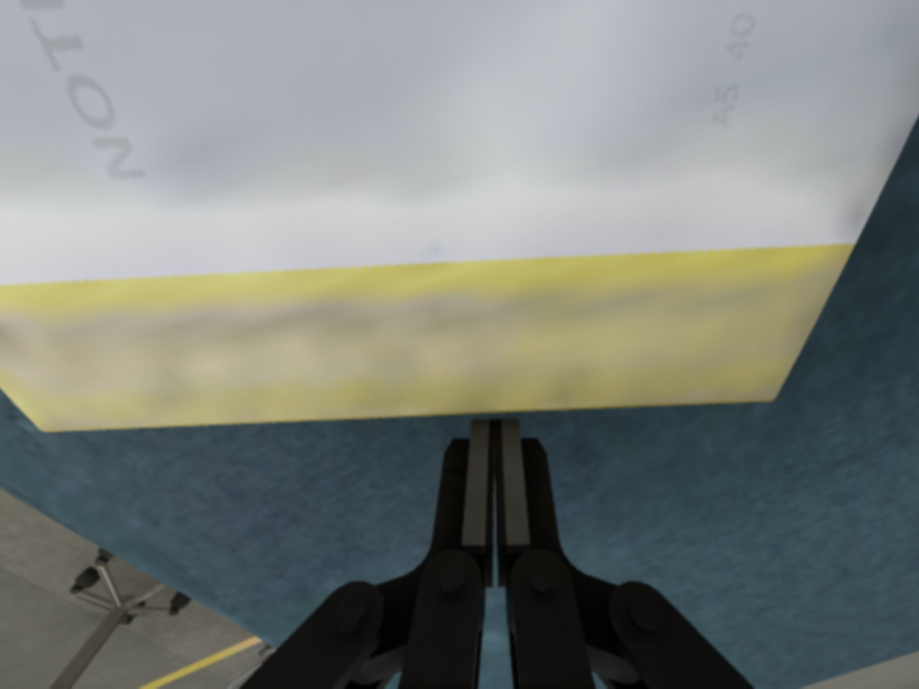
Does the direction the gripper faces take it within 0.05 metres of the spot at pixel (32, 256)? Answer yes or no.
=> no
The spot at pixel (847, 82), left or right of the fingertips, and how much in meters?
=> right by 0.060 metres
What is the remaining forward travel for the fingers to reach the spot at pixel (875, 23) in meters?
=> 0.013 metres
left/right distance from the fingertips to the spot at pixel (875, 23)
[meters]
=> right by 0.061 metres
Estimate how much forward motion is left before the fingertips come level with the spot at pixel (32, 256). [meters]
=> 0.009 metres
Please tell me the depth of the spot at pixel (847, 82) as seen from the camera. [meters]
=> 0.067 metres
